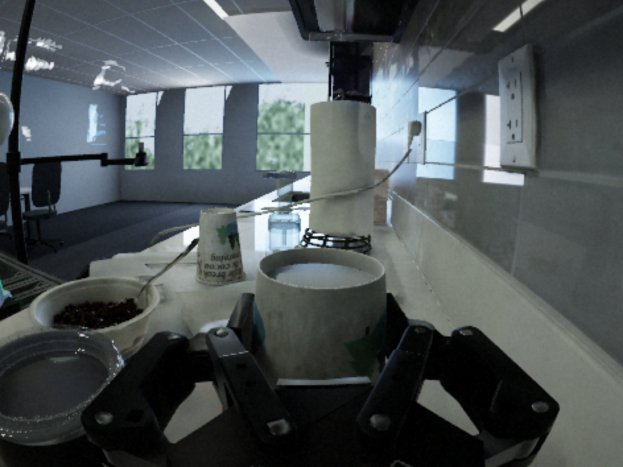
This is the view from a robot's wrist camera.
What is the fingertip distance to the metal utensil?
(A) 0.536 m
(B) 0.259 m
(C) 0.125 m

B

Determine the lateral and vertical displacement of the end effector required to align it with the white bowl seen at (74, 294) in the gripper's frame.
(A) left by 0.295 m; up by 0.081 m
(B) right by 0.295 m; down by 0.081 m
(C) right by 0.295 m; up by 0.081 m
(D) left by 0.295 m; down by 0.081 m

D

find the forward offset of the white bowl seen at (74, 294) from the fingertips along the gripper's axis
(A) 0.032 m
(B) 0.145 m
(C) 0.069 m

B

